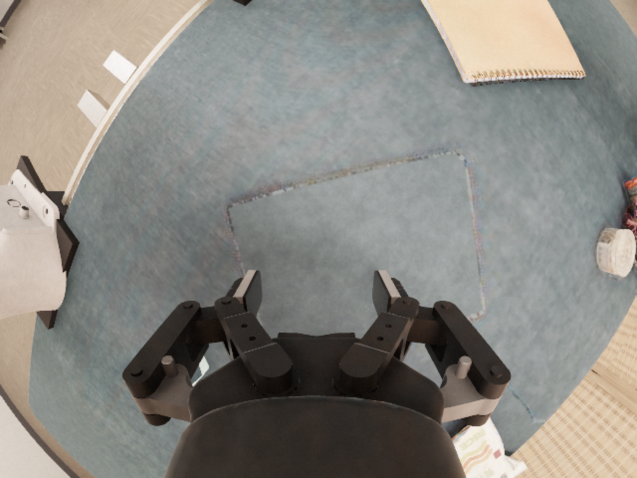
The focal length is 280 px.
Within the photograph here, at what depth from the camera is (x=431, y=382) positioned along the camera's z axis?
78 mm

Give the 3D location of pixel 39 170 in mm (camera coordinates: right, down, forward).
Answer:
(-1628, -398, 1008)

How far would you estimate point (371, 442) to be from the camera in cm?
3.7

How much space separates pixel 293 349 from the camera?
0.319ft

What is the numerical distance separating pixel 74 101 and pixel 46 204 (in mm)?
1393

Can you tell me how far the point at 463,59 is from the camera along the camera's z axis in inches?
8.09

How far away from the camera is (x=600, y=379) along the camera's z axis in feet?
1.685

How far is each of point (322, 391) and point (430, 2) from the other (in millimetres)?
335

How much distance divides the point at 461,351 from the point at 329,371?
5.2 cm

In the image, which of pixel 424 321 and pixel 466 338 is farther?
pixel 424 321

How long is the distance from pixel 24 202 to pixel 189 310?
0.366 meters

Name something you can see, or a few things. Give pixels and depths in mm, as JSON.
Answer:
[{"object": "tan notebook", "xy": [507, 43], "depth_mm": 199}]

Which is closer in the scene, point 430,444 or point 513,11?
point 430,444

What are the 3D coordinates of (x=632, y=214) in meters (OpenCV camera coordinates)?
(0.422, -0.033, 0.200)

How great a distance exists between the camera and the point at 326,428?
3.9cm

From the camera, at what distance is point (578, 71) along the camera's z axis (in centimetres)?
19.4

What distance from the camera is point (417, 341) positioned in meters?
0.124

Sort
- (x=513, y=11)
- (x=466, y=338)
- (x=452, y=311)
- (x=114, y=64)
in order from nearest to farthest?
(x=466, y=338)
(x=452, y=311)
(x=513, y=11)
(x=114, y=64)
